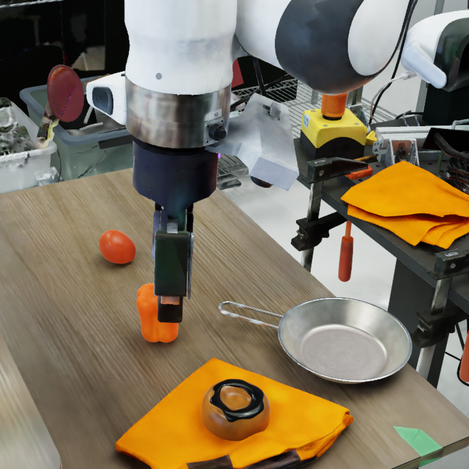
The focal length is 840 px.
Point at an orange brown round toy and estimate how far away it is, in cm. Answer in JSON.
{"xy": [243, 412], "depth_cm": 73.2}
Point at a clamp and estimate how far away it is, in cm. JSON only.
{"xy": [307, 234], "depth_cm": 118.7}
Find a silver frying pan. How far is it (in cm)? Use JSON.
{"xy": [350, 355], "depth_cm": 87.0}
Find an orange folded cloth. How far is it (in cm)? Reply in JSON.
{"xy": [418, 213], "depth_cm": 106.4}
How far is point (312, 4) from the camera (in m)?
0.603
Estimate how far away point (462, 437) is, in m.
0.778
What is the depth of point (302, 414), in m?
0.767
